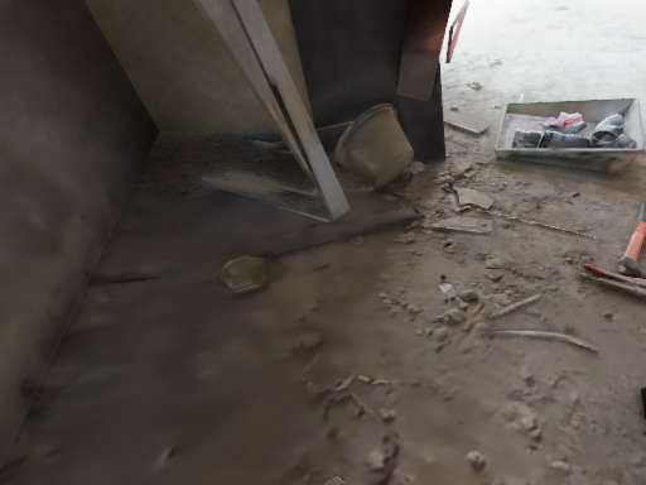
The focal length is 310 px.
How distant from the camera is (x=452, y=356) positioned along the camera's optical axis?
628mm

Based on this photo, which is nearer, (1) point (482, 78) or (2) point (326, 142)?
(2) point (326, 142)

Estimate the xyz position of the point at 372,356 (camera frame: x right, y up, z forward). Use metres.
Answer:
(0.104, -0.239, 0.645)

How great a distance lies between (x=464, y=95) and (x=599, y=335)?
104.2 cm

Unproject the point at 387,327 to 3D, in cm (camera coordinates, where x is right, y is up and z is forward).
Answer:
(14.3, -18.8, 68.0)

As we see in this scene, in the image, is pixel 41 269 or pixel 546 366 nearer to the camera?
pixel 546 366

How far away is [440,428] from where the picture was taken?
55.2cm

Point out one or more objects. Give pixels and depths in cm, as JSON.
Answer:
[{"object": "long grey strip", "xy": [347, 230], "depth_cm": 87.0}, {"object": "hammer", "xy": [628, 259], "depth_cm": 69.7}, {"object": "beige bucket", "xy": [374, 148], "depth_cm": 86.8}, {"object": "long pale batten", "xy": [278, 66], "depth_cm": 74.7}, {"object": "flat angular shard", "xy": [472, 197], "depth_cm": 88.8}]

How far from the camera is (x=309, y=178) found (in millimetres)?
997

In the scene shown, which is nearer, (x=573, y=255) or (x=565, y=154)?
(x=573, y=255)

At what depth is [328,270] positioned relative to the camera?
0.799 meters

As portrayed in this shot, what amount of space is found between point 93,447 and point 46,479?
86 mm

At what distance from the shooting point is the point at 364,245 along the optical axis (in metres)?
0.837

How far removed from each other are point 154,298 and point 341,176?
664mm

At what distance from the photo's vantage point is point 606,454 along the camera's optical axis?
505 mm

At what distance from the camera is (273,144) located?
3.955ft

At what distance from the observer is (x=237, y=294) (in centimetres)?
78.4

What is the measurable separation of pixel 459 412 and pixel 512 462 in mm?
100
